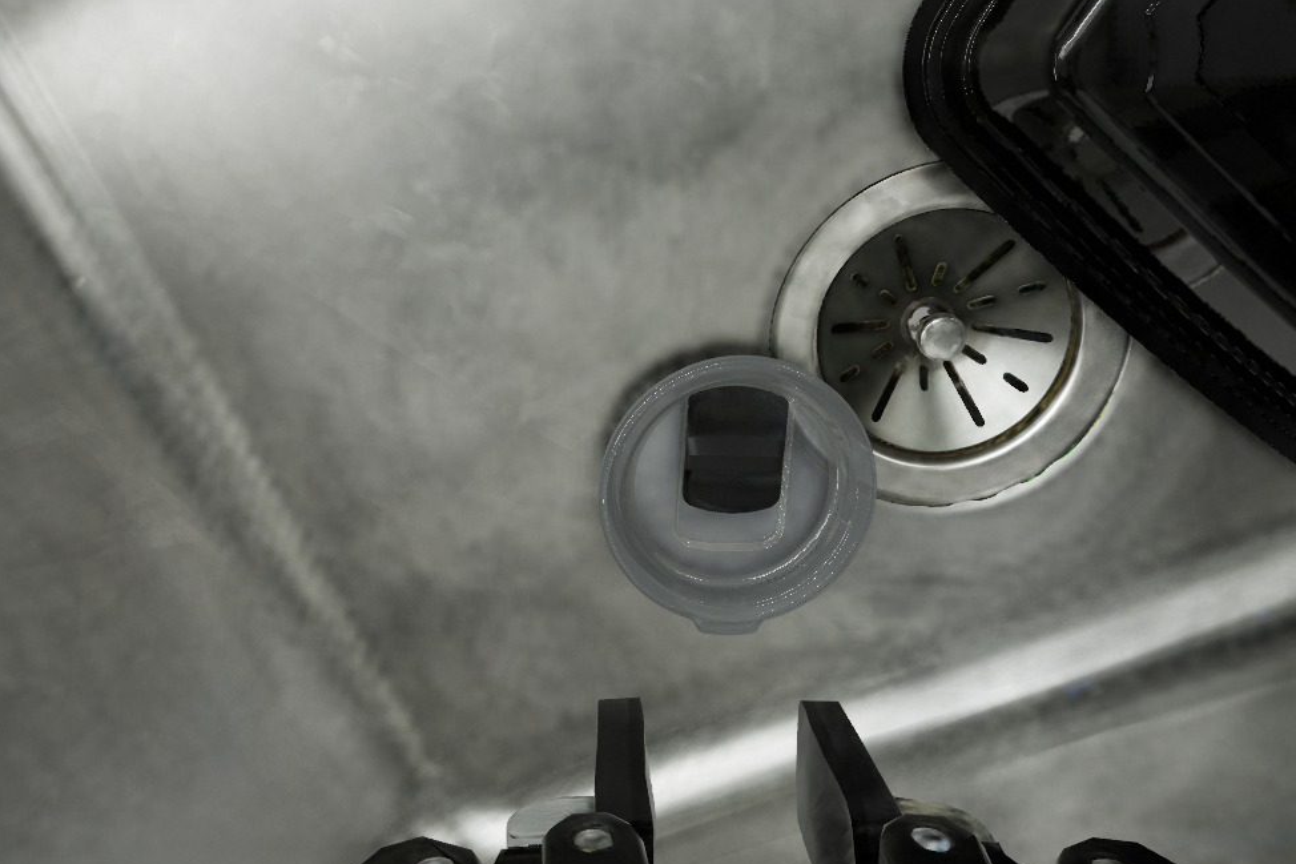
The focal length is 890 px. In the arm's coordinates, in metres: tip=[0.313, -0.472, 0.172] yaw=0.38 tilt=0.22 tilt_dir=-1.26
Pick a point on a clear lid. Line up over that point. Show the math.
Clear lid: at (740, 503)
Going straight down, the gripper lands at: (676, 441)
Error right in the picture ≈ 0.022 m
Error up in the picture ≈ -0.022 m
Picture right, in the arm's axes = (cos(yaw), sin(yaw)) = (cos(0.38), sin(0.38)) = (0.929, 0.371)
Picture up, in the arm's axes = (-sin(yaw), cos(yaw)) = (-0.371, 0.929)
Move = error right × picture right + error up × picture up = 0.022 × (0.929, 0.371) + (-0.022) × (-0.371, 0.929) = (0.029, -0.012) m
New position = tip + move = (0.313, -0.472) + (0.029, -0.012) = (0.342, -0.484) m
Distance to move = √(0.029² + (-0.012)²) = 0.031 m
Lined up before the move (within 0.02 m)? 0.031 ≥ 0.02, so no
